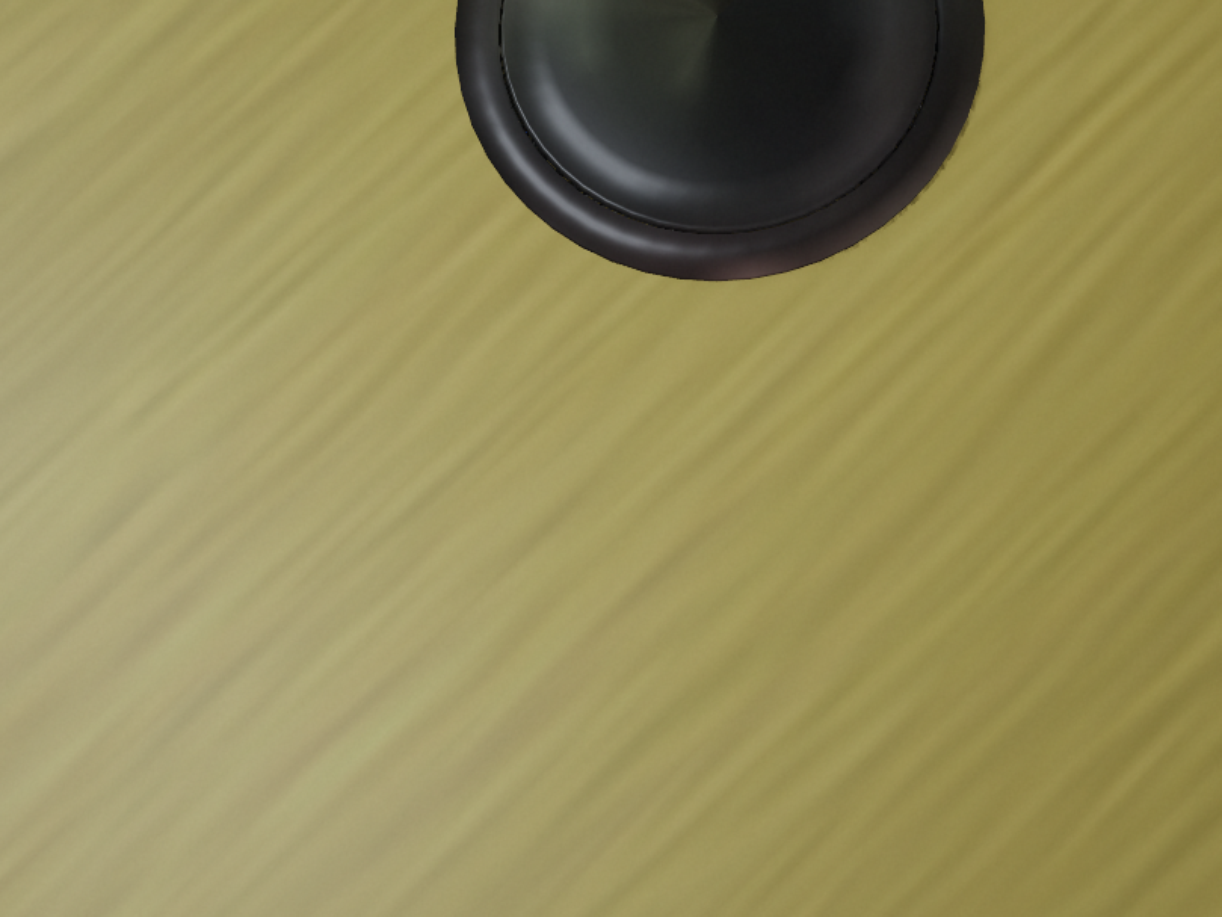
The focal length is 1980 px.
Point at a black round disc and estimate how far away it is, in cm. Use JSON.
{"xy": [612, 52], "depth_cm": 22.6}
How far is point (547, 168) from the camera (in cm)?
22.4
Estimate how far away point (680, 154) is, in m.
0.223
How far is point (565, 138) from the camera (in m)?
0.225
